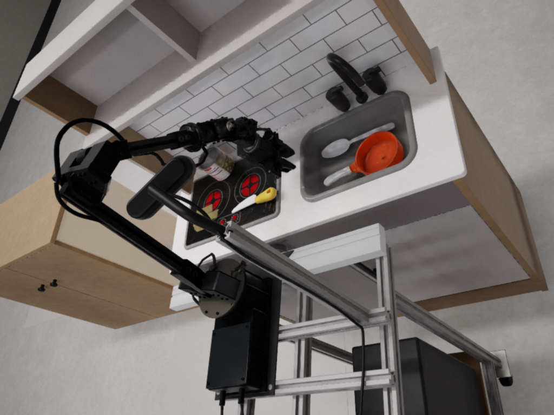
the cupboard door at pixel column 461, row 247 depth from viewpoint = 94.6 cm
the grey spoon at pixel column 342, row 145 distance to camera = 96.7 cm
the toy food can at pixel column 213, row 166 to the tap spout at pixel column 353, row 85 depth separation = 16.3 cm
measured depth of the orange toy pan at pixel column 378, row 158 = 89.3 cm
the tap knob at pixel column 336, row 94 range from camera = 90.3 cm
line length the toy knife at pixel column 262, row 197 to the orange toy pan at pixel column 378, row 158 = 24.3 cm
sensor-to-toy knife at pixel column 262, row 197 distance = 95.3 cm
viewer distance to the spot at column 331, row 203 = 86.2 cm
